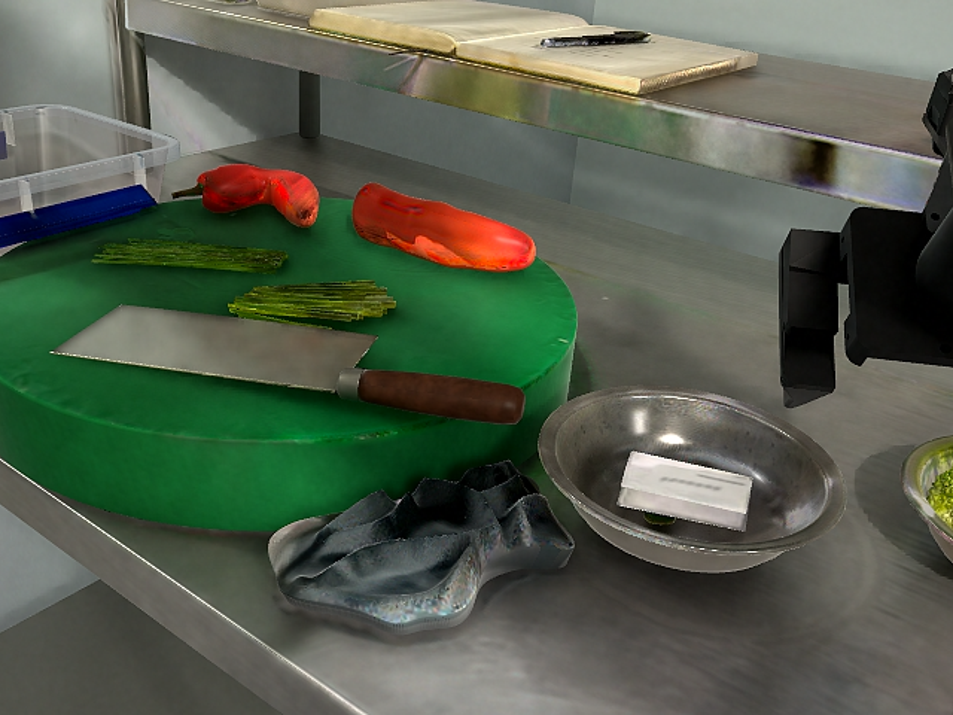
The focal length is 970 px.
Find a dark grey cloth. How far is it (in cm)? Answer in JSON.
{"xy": [401, 581], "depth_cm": 53.8}
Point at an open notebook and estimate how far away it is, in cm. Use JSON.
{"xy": [401, 23], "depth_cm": 90.9}
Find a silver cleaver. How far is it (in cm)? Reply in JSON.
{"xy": [495, 404], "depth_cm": 57.4}
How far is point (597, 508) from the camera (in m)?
0.56
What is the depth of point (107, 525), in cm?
59.7
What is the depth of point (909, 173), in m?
0.67
